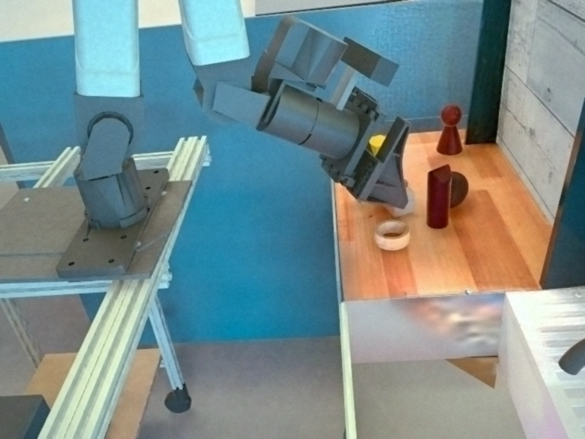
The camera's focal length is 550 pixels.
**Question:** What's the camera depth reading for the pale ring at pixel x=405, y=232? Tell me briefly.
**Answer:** Roughly 63.7 cm from the viewpoint.

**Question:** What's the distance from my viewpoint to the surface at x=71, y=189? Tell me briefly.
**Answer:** It's 70.0 cm away.

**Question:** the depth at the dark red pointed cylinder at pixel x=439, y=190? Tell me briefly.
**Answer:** Approximately 63.4 cm.

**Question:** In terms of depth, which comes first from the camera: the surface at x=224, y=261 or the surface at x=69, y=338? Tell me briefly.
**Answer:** The surface at x=224, y=261 sits closer.

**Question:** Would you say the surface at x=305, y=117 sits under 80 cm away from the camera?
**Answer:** Yes.

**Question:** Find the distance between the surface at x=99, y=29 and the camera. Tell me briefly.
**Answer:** 49.0 cm, roughly.

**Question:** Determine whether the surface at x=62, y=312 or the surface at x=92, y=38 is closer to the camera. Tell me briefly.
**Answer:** The surface at x=92, y=38.

